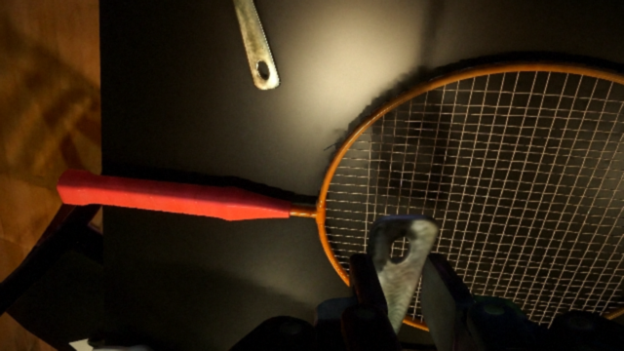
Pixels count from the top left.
What's the range from the camera to the spot at x=490, y=80? Answer in a sentence.
Answer: The camera is 337 mm from the spot at x=490, y=80.
Depth reading at the badminton racket at x=163, y=198? Tell me briefly.
Answer: Close to 427 mm.
Camera-to-metal spatula at x=260, y=44 range? Answer in a sentence.
Answer: The metal spatula at x=260, y=44 sits about 345 mm away.
Between the metal spatula at x=260, y=44 and the badminton racket at x=163, y=198, what's the distance? Tell me briefly.
Answer: roughly 164 mm
Say the depth of the spot at x=70, y=178. Answer in a sentence.
Answer: That's 435 mm.
Distance from camera to the spot at x=337, y=266 minus distance to the spot at x=419, y=24: what is it? Tell me briefly.
Answer: Close to 140 mm.
Which is nearer to the camera, would you say: the spot at x=392, y=320 or the spot at x=581, y=183? Tell me briefly.
Answer: Should be the spot at x=392, y=320.
What depth does the camera see the spot at x=212, y=346 at? Answer in a sentence.
Answer: I'd say 609 mm.
